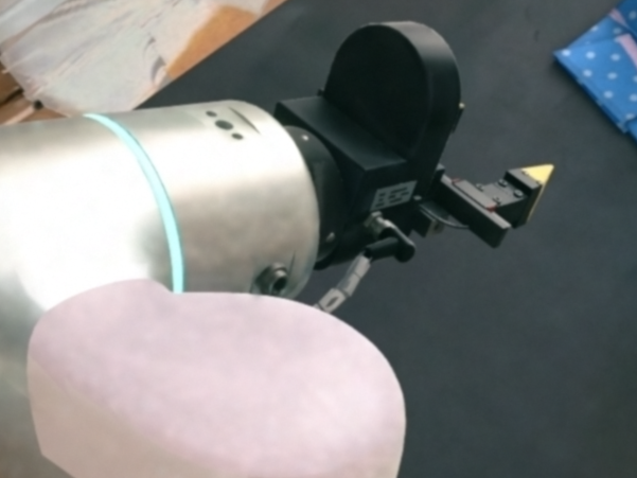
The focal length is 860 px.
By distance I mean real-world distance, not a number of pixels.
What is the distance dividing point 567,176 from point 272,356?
627mm

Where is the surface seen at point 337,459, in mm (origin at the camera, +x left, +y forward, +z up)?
(-5, 239, -62)

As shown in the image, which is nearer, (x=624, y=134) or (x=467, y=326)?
(x=467, y=326)

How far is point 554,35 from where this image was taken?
0.92 meters

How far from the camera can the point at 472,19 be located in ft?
3.15

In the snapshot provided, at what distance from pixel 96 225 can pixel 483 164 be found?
0.61 metres

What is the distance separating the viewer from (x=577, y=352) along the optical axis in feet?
2.38

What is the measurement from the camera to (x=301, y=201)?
354 mm

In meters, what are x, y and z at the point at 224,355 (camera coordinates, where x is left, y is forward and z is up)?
(0.028, 0.258, -0.035)

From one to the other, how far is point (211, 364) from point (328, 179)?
0.15 m

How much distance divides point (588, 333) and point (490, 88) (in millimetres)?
299

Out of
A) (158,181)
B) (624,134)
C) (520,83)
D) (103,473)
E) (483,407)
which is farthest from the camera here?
(520,83)

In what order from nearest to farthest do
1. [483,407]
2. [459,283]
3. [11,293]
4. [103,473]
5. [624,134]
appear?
[103,473] → [11,293] → [483,407] → [459,283] → [624,134]

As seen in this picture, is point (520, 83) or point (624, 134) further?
point (520, 83)

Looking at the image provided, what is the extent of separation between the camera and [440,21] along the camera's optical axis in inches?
38.07

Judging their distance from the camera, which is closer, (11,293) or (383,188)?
(11,293)

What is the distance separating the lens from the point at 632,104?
33.24 inches

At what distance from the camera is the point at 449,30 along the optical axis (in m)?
0.96

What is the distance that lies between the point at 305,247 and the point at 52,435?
0.14 meters

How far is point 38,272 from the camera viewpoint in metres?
0.27

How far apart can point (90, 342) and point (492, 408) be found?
515mm

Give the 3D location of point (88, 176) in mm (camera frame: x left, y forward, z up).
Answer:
(78, 298, 21)

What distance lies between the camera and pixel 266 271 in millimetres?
348
